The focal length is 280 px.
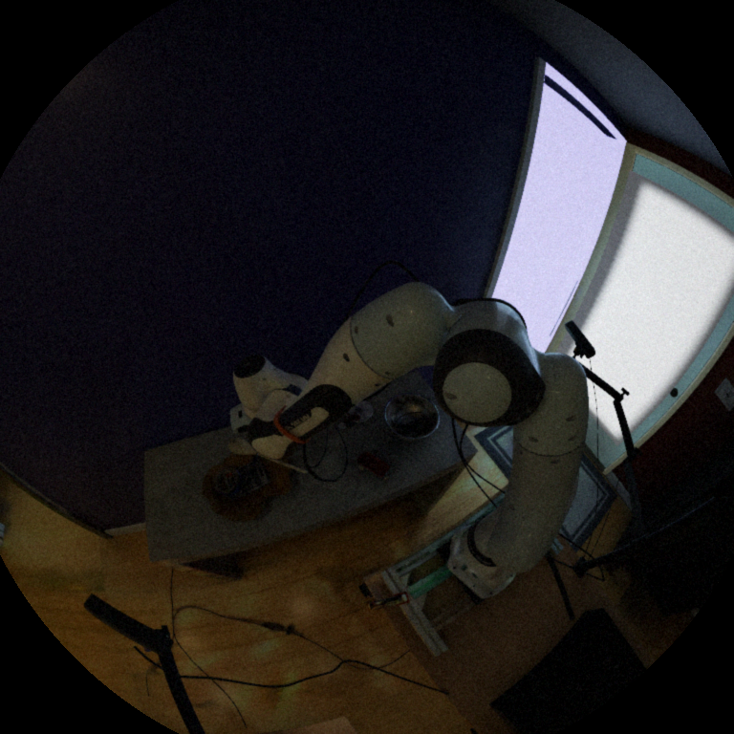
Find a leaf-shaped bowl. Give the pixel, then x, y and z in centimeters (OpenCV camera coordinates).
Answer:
[254, 508], at (-33.2, 41.9, 72.3)

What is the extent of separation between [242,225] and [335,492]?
0.792 metres

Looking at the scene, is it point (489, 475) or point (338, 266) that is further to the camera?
point (489, 475)

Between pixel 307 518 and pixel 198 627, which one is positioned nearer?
pixel 307 518

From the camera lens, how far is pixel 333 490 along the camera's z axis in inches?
32.68

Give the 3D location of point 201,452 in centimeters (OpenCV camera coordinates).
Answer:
(-59.9, 30.9, 87.4)

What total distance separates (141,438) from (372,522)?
122.7 cm

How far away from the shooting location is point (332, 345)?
0.392 m

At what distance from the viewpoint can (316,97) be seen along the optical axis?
40.9cm

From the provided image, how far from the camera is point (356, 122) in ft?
1.597

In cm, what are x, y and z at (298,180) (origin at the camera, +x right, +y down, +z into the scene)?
(-15.6, -42.7, 54.0)

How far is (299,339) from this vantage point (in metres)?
0.867

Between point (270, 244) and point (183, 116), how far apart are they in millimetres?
383

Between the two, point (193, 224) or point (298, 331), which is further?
point (298, 331)

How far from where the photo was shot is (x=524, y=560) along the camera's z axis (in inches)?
12.24

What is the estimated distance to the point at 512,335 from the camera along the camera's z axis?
26.2cm

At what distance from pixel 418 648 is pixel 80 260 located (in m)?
1.252

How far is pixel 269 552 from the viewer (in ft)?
4.098
